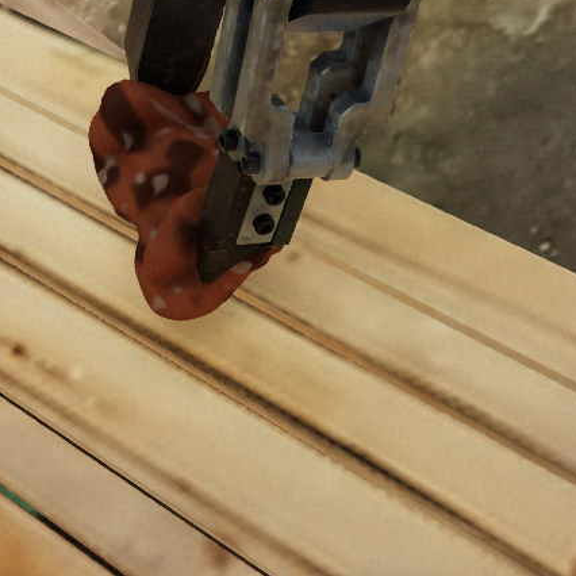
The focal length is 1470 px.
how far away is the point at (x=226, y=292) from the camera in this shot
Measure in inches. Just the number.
15.4
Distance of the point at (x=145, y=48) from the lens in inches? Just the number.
15.8
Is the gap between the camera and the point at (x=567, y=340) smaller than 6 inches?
no
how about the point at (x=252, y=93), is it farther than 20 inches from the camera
no
